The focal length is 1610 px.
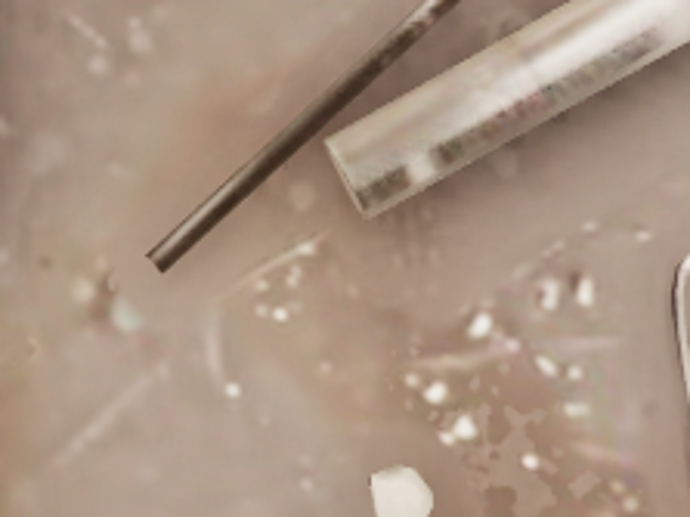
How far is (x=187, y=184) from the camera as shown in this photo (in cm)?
14.7

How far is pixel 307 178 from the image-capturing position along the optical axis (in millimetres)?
147

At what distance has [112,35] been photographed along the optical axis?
5.92 inches

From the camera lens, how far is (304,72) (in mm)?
149

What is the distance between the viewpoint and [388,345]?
14.4 cm

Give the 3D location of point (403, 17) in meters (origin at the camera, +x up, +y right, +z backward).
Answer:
(0.022, 0.005, -0.150)

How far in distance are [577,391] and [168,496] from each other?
0.037 m

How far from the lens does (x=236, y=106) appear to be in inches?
5.85

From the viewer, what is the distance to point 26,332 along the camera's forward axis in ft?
0.476

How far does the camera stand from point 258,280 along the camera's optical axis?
5.72 inches

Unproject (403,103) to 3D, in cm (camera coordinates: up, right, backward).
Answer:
(1.3, 0.5, -13.9)
